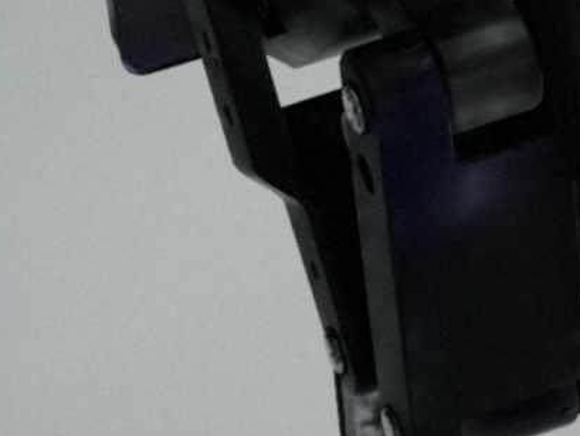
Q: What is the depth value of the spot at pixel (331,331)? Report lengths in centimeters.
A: 42.2 cm
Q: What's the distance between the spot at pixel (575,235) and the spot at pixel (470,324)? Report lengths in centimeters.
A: 1.5 cm
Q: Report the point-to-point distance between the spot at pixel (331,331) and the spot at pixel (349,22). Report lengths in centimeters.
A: 4.1 cm
